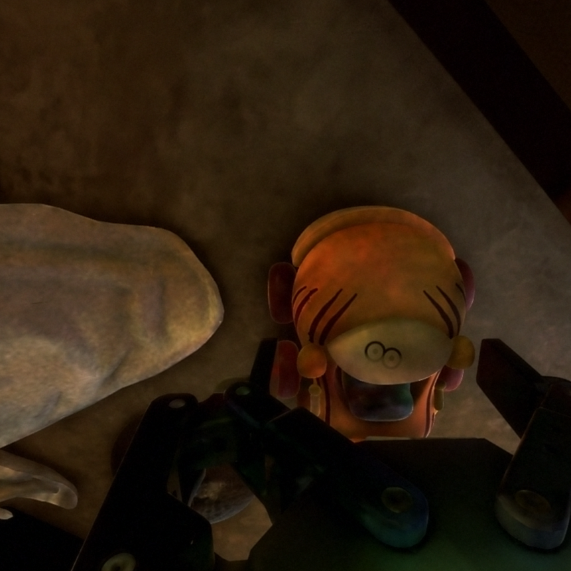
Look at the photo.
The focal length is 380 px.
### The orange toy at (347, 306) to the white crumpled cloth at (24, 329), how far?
5.4 inches.

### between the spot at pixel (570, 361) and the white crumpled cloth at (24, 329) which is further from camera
The spot at pixel (570, 361).

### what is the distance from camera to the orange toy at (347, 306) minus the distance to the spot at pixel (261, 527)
-4.4 inches.

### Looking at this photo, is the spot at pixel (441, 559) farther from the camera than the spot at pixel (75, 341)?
No.

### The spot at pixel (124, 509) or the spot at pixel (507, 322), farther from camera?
The spot at pixel (507, 322).

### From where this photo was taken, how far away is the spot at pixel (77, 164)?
7.2 inches.

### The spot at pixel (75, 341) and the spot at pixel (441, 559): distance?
6.9 inches.

